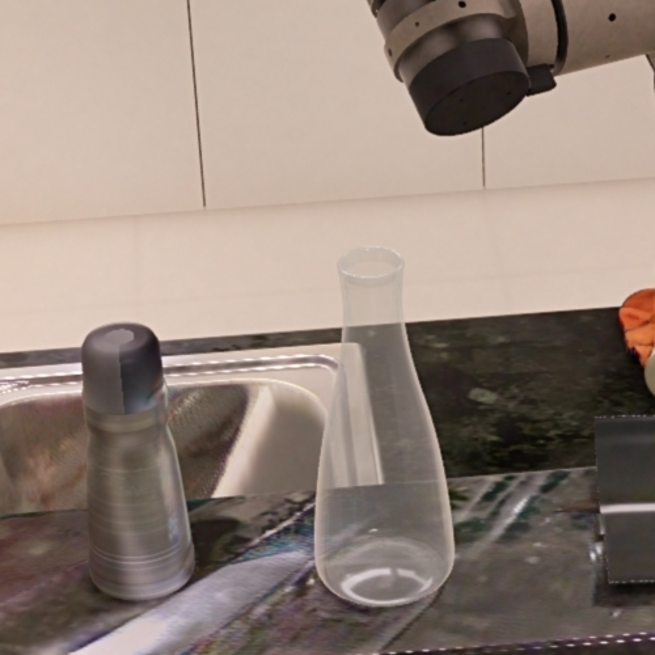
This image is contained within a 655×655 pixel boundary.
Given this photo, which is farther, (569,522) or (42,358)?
(42,358)

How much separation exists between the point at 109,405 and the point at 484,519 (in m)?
0.31

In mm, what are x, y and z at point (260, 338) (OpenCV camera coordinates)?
(-64, 11, 2627)

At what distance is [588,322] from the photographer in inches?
103.22

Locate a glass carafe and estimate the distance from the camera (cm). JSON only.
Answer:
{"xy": [387, 444], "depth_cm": 186.3}

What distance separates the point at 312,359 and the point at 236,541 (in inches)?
23.74

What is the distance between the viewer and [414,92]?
2567mm

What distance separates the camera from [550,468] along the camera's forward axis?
7.907 feet

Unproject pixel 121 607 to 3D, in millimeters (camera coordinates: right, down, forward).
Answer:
(-144, 195, 1937)

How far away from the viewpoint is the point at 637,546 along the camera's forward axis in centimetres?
196.2

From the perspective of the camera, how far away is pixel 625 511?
6.569ft

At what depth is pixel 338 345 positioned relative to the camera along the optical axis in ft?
8.54

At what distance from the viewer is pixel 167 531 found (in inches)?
75.65

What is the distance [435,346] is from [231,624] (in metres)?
0.73

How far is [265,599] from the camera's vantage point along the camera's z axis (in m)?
1.94

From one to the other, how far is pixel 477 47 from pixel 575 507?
0.65 metres

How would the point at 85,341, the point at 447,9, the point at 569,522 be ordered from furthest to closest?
the point at 447,9 > the point at 569,522 > the point at 85,341

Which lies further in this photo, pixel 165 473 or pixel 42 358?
pixel 42 358
